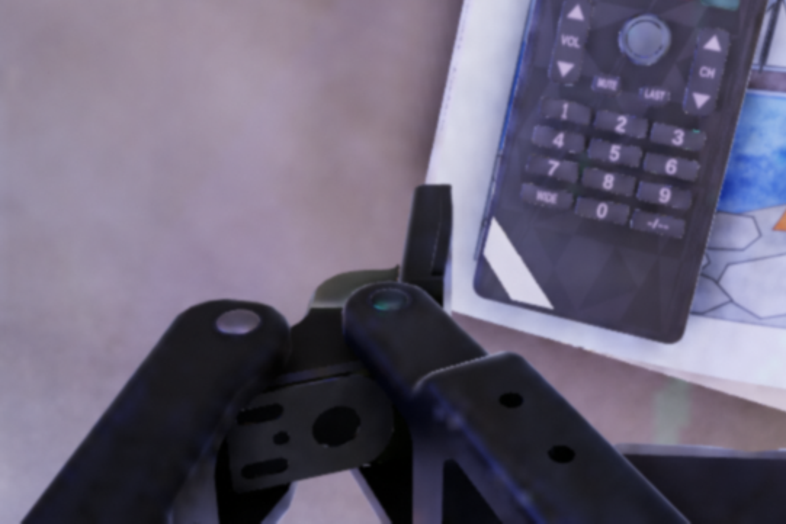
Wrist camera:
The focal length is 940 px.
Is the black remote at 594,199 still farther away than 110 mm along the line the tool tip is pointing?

No.

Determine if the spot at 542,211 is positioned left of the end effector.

Yes.

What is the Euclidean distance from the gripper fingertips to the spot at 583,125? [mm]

About 67 mm.

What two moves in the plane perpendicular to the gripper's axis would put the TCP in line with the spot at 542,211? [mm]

12 mm left / 26 mm down.

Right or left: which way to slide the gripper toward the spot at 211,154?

Left.

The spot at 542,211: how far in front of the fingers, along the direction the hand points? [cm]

About 6.1 cm.

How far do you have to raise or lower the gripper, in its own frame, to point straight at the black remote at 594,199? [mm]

22 mm down.

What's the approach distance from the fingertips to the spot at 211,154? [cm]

About 9.4 cm.

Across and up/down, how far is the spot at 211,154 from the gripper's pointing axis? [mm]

105 mm left / 24 mm down.

